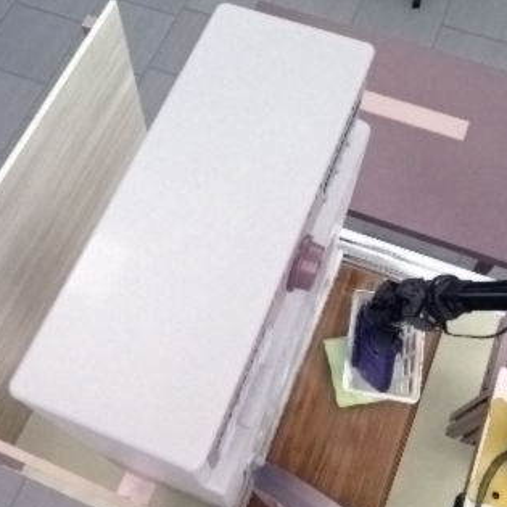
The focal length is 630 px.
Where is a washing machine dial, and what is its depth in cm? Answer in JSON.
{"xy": [300, 272], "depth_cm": 48.9}
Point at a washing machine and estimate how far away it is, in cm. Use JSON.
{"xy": [237, 174], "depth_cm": 47.8}
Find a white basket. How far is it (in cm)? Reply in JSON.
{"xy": [361, 385], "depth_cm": 88.7}
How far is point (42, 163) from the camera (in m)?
0.79
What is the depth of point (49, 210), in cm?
84.3
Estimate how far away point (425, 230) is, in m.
1.13
